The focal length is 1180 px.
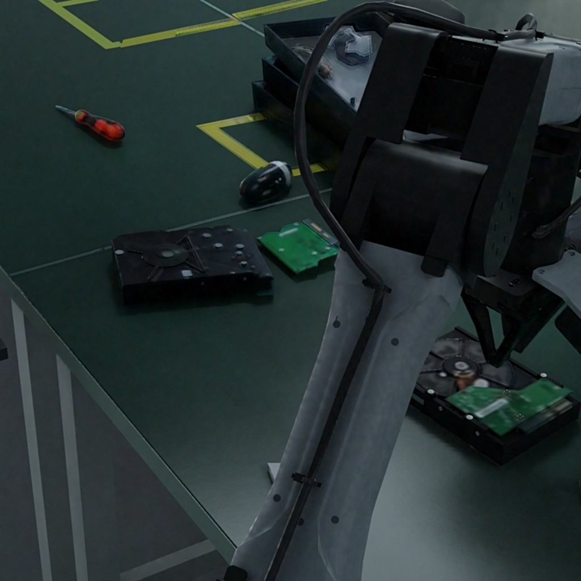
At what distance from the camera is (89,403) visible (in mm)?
1238

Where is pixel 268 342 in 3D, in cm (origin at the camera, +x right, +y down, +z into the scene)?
(-2.0, 4.9, 110.6)

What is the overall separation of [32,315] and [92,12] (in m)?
0.85

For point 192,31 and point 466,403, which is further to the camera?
point 192,31

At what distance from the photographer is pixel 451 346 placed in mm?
1068

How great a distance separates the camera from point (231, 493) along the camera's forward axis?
3.046 ft

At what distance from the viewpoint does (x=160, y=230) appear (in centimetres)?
123.1

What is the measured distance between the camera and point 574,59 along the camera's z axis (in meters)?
0.78

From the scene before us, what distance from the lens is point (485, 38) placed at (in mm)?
675

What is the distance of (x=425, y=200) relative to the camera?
626 millimetres

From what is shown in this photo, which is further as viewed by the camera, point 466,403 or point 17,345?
point 17,345

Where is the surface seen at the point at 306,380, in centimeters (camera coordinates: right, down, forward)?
(1.4, 8.1, 105.8)

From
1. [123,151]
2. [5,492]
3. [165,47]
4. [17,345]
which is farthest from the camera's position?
[5,492]

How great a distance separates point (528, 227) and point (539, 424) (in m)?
0.18

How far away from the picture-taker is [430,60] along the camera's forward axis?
671 mm

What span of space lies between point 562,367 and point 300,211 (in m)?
0.38

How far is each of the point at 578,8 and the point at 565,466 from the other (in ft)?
3.88
